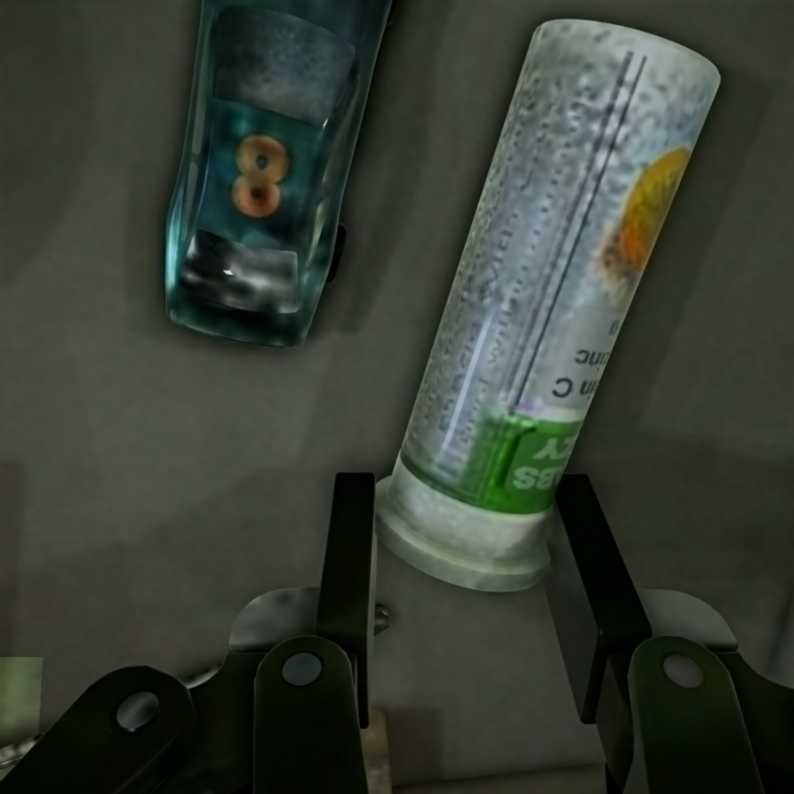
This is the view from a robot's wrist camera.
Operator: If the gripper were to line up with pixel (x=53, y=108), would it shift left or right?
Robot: Left.
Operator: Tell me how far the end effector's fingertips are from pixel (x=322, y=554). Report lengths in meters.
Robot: 0.036 m.
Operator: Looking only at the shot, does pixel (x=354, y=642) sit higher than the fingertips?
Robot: No.
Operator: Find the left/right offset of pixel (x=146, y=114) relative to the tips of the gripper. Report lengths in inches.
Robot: 2.1 in left.
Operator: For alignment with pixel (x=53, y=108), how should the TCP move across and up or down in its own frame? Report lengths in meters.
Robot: 0.066 m left, then 0.069 m up.
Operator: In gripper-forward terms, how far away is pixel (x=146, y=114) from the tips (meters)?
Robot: 0.019 m.
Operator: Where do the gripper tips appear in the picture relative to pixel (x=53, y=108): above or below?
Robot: Below.
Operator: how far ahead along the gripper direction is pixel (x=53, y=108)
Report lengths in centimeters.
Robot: 1.7 cm.
